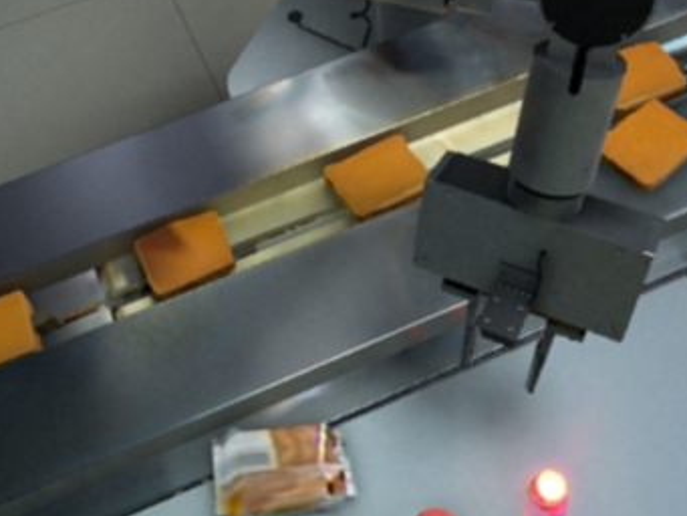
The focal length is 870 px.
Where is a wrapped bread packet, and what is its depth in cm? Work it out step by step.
Pixel: (260, 468)
Edges: (213, 477), (350, 469)
Size in pixels = sqrt((350 - 213)^2 + (477 - 469)^2) = 137 px
Actual size: about 11.3 cm
Distance = focal length * actual size / size in pixels = 870 * 11.3 / 137 = 71.8 cm
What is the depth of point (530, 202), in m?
0.532
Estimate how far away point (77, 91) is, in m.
2.073
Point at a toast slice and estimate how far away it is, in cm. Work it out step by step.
Pixel: (206, 242)
Edges: (145, 271), (227, 235)
Size in pixels = sqrt((227 - 145)^2 + (271 - 235)^2) = 90 px
Actual size: about 8.5 cm
Distance = focal length * actual size / size in pixels = 870 * 8.5 / 90 = 82.2 cm
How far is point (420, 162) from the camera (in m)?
0.878
